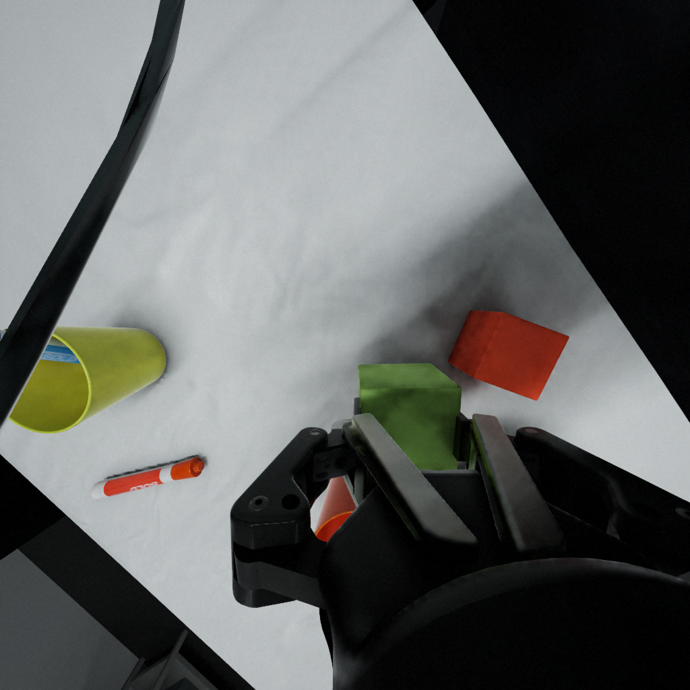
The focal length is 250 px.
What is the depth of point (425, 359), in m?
0.24
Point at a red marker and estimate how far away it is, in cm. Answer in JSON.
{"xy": [142, 482], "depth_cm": 25.4}
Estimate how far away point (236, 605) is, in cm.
29.9
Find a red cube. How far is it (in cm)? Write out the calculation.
Location: (521, 353)
Endpoints: (494, 385), (520, 318)
Size in the image = √((520 - 494)² + (385 - 318)²) = 72 px
Physical size ≈ 5.3 cm
Distance from the camera = focal length · physical size / size in the image = 250 · 5.3 / 72 = 18.4 cm
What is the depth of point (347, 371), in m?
0.25
